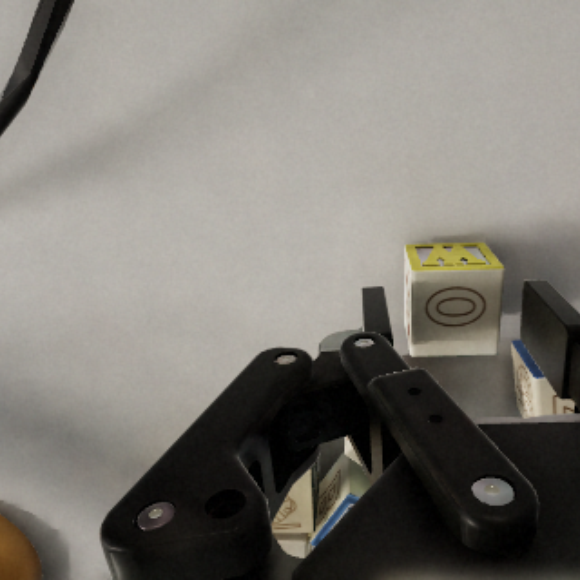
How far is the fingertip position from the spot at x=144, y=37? 13.3 cm
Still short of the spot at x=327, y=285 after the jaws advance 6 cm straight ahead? No
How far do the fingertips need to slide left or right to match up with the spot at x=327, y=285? 4.2 cm left
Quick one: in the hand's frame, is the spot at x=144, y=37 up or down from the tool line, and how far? 8.4 cm up
